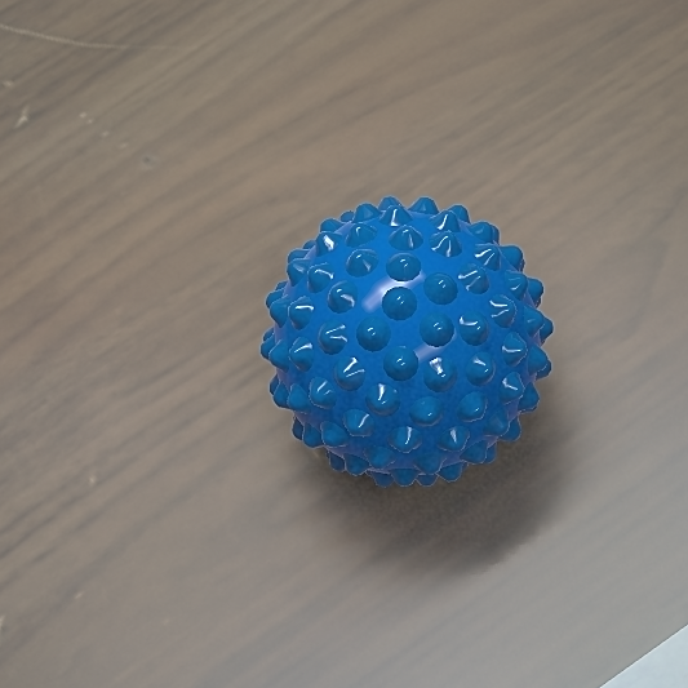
Give me the depth of point (586,84).
=> 68.5 cm
Tell me how far into the scene point (154,49) sits, measured from the camera.
=> 71.3 cm
depth of point (114,402)
=> 66.0 cm
Estimate the camera's range to point (240,409).
=> 65.3 cm
What's the camera depth reading for point (217,216)?
=> 68.3 cm
What's the distance to point (409,638) from the camera position?
=> 61.5 cm
